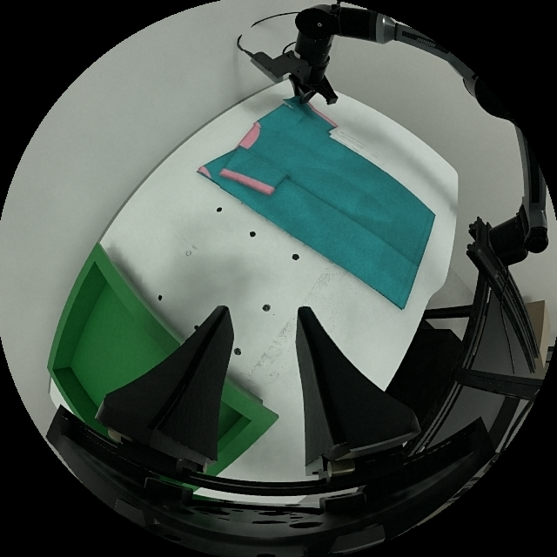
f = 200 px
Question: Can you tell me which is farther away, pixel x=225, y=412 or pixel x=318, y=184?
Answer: Of the pair pixel x=225, y=412 and pixel x=318, y=184, the one farther out is pixel x=318, y=184.

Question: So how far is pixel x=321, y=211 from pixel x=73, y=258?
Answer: Between pixel x=321, y=211 and pixel x=73, y=258, the distance is 0.468 meters.

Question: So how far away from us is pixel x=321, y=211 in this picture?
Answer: The depth of pixel x=321, y=211 is 0.281 meters.

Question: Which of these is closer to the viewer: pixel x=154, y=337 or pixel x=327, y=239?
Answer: Of pixel x=154, y=337 and pixel x=327, y=239, the camera is closer to pixel x=154, y=337.

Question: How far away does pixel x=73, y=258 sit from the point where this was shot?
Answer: In camera coordinates, pixel x=73, y=258 has a depth of 0.227 meters.

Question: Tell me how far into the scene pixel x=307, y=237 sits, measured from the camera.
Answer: Along the camera's viewing axis, pixel x=307, y=237 is 0.272 meters out.

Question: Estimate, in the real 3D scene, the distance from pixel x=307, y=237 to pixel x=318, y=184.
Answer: Between pixel x=307, y=237 and pixel x=318, y=184, the distance is 0.102 meters.

